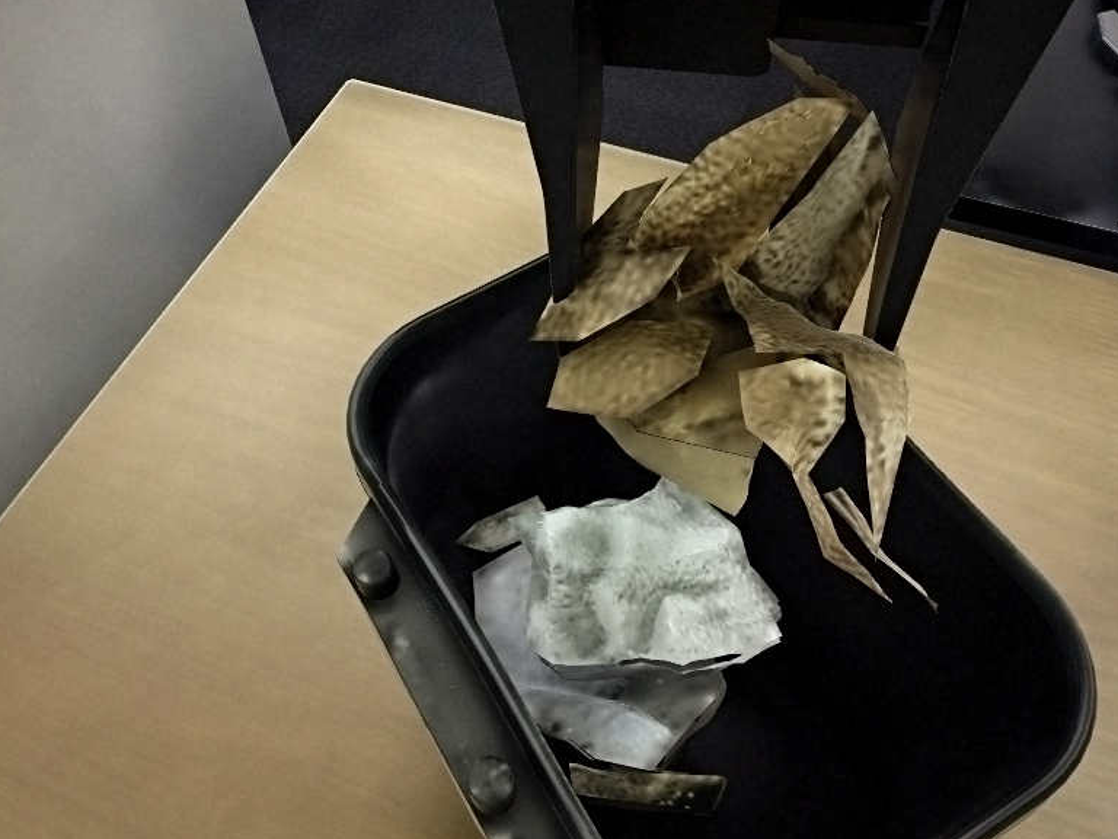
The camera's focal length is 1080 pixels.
How wide does the hand have to open to take the crumpled white paper at (x=622, y=590)?

6.6 centimeters

Which object, the crumpled white paper at (x=622, y=590) or the crumpled brown paper at (x=671, y=354), has more distance to the camera?

the crumpled white paper

Any idea how far the crumpled white paper at (x=622, y=590) is from the crumpled brown paper at (x=671, y=354)?

8.7 centimeters

